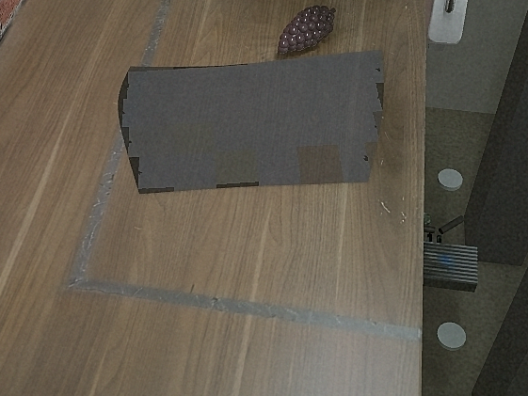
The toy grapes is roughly 0.06m across.
